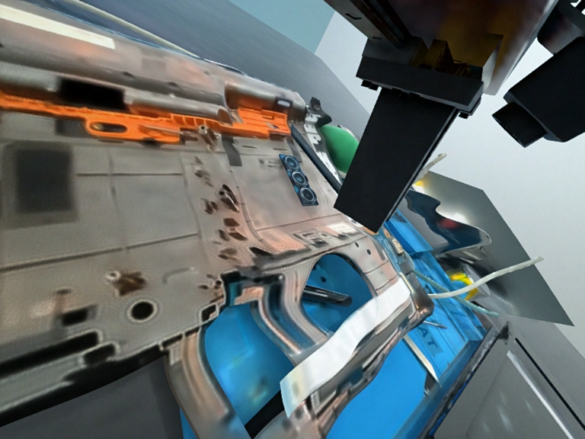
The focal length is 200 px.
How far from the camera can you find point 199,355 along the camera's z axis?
0.10m

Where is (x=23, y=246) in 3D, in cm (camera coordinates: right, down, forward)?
(-10.6, 1.1, 8.0)

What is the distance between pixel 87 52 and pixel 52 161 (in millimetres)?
63

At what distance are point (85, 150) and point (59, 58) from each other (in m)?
0.05

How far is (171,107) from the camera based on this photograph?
0.13m

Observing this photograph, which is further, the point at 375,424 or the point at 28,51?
the point at 375,424

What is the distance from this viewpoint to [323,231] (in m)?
0.16

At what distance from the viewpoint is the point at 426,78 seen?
2.41 inches

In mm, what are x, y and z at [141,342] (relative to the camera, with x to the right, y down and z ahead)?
(-62, 50, 83)

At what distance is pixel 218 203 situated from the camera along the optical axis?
0.418 feet

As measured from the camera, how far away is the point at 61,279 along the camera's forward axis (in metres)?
0.08

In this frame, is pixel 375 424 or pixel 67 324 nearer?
pixel 67 324

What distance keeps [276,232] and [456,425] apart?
167 mm

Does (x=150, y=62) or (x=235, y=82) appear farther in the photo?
(x=235, y=82)

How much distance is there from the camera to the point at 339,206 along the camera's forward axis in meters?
0.12

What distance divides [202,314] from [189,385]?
1.08 inches

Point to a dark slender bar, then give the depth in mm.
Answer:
(330, 177), 129 mm

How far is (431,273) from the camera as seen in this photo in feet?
0.80
